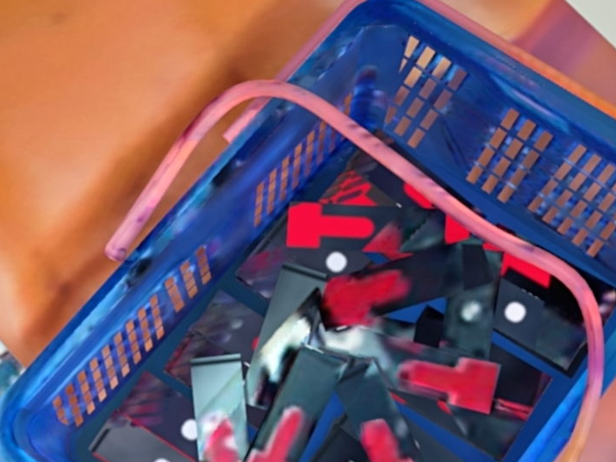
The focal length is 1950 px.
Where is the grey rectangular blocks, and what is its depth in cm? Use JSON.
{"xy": [306, 390], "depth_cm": 80.9}
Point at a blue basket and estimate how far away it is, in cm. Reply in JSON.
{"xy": [375, 49], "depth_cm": 79.3}
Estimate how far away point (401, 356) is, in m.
0.81
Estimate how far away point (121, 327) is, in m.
0.78
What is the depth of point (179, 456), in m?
0.81
